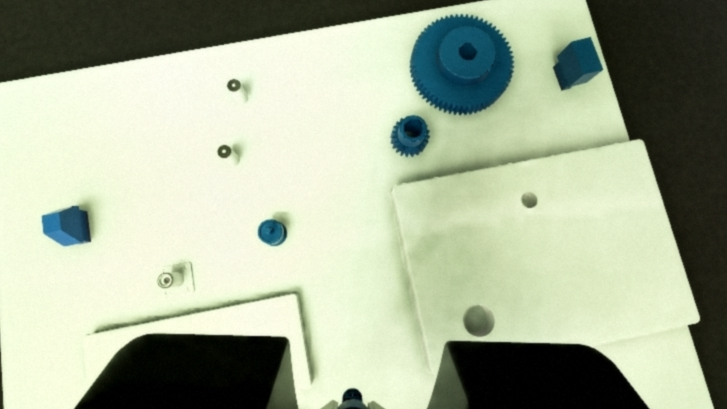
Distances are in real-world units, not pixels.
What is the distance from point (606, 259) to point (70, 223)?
0.964ft

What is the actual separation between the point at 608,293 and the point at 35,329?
31.9 cm

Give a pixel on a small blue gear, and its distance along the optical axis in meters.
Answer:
(410, 143), 0.231 meters

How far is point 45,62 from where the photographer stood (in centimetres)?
25.6

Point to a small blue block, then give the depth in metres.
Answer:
(65,221), 0.213 metres

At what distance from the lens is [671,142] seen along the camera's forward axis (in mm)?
260

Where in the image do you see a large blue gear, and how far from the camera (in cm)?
(462, 63), 23.5 cm

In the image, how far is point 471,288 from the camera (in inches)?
8.75

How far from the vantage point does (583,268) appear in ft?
0.741

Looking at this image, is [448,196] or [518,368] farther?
[448,196]

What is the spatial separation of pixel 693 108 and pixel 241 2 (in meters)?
0.302

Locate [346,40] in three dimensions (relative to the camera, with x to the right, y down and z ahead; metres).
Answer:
(-0.011, -0.105, 0.258)

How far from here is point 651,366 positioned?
232 millimetres

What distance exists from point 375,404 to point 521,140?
181 mm

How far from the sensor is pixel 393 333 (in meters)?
0.231

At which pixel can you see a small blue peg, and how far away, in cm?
(278, 232), 22.4 cm

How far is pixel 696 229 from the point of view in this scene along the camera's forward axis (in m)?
0.252

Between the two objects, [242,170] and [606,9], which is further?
[606,9]

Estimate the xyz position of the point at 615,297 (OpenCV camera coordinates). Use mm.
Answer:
(137, 51, 224)

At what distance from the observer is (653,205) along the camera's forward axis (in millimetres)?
232

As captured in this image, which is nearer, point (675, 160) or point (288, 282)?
point (288, 282)
